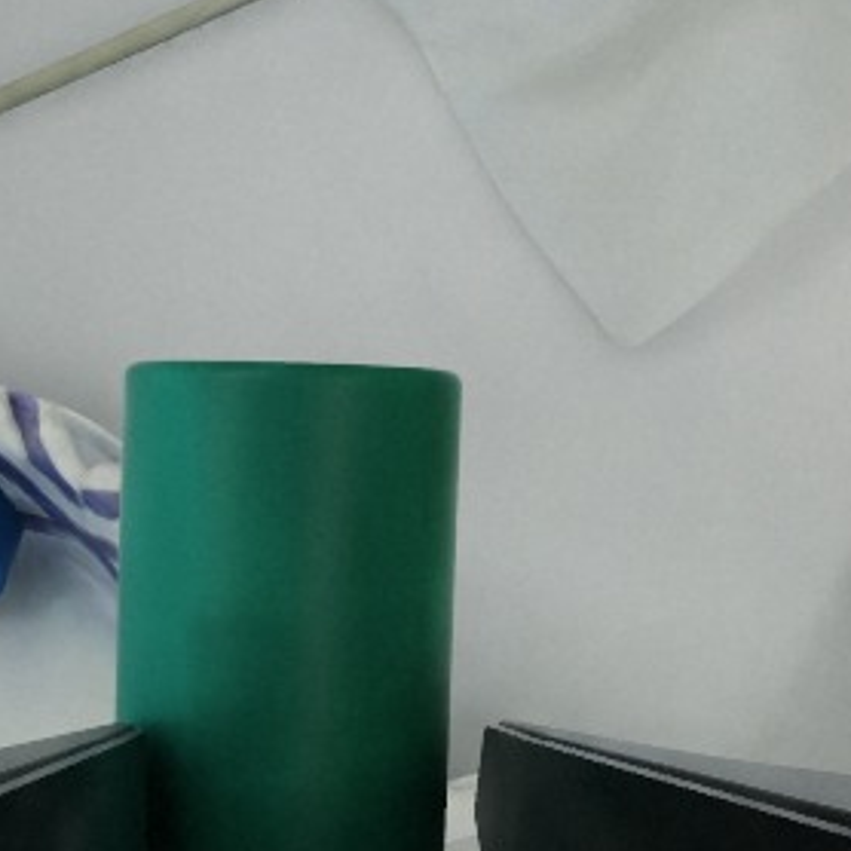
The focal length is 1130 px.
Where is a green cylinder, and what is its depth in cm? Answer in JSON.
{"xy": [286, 745], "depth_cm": 8.5}
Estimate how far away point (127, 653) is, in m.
0.093
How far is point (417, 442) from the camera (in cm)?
8.8
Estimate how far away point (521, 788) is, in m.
0.084
